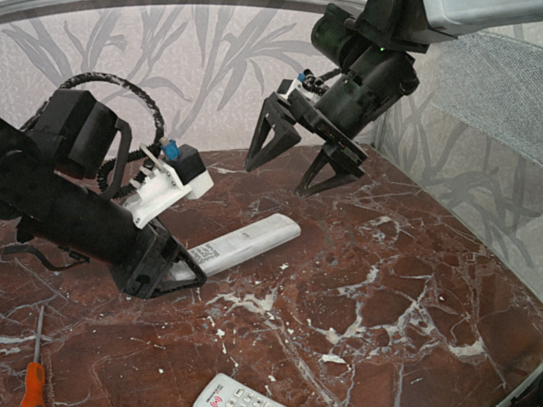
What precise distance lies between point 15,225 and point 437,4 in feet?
1.310

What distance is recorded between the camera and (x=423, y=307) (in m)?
0.403

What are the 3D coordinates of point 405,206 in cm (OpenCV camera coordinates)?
(27.6, 0.8, 62.1)

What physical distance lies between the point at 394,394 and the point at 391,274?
0.197m

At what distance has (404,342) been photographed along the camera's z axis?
353 mm

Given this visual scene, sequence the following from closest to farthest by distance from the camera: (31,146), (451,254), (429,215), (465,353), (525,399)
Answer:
1. (31,146)
2. (525,399)
3. (465,353)
4. (451,254)
5. (429,215)

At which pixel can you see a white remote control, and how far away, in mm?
(244, 249), 375 mm

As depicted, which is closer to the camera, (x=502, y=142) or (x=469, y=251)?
(x=502, y=142)

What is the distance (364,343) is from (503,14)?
365mm

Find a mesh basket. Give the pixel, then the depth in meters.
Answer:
(459, 115), 0.544 meters

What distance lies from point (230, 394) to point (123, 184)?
466mm

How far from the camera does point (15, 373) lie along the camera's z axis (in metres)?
0.240

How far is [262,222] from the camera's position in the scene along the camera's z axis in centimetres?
42.6

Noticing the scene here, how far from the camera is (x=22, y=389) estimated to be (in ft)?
0.750

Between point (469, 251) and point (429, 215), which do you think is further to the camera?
point (429, 215)

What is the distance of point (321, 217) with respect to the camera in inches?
22.10

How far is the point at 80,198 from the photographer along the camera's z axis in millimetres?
234

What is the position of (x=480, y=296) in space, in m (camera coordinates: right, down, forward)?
(0.332, 0.150, 0.420)

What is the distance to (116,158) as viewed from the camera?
0.874 ft
